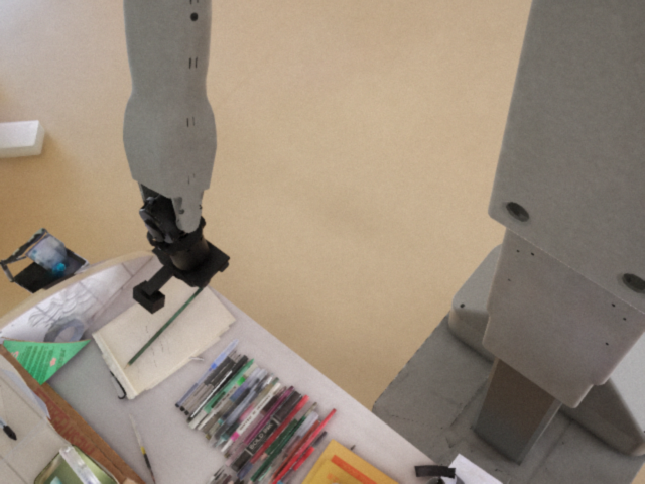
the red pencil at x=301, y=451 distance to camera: 42.9 in
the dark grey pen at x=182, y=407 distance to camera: 44.7 in
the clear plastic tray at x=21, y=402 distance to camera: 39.0 in
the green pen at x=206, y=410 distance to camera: 44.4 in
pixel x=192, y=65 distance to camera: 35.8 in
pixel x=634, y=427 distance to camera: 56.0 in
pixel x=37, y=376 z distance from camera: 45.4 in
